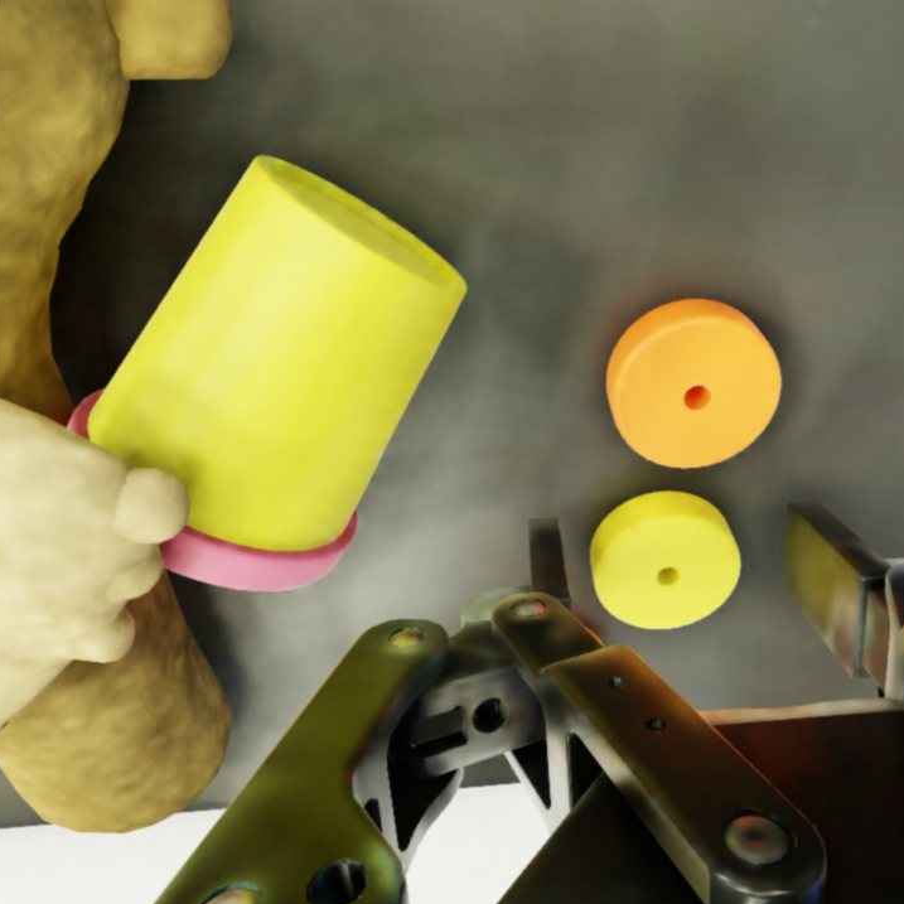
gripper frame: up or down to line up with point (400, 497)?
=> up
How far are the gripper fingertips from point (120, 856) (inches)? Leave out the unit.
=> 6.6
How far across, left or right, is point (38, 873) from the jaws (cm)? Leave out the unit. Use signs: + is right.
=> -16.1
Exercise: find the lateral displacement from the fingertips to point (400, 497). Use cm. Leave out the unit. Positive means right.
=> -6.1
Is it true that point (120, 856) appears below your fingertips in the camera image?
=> yes
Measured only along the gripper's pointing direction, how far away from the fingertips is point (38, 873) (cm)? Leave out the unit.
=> 1.0
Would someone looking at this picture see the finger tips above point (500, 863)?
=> yes
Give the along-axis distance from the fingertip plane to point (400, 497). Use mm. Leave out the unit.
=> 6
